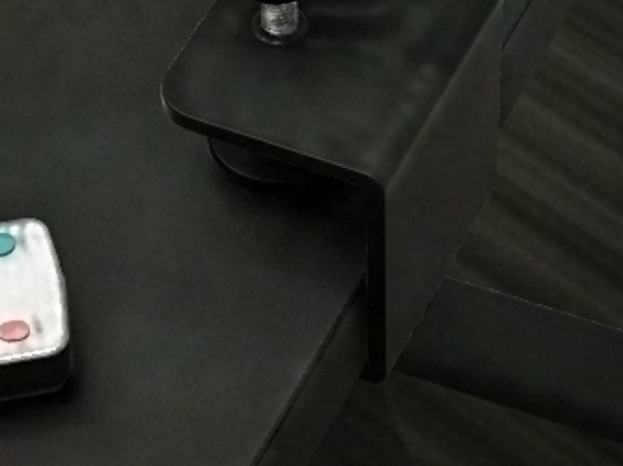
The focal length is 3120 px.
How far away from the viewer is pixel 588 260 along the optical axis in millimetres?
1937

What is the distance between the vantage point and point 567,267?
1934mm

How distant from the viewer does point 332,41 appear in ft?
2.64

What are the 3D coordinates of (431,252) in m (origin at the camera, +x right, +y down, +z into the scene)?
(0.032, 0.005, 0.834)

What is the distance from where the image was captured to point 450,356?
1.80 metres

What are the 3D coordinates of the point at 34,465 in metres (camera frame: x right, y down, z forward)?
(-0.068, 0.057, 0.771)

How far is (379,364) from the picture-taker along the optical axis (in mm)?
826

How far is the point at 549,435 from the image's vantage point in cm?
184.6

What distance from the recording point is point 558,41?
6.791ft

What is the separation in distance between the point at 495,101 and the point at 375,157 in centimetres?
8.0

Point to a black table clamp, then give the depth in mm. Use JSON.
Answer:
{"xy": [394, 114], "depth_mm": 787}

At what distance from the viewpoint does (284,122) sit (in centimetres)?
78.6

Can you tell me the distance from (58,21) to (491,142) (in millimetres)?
127
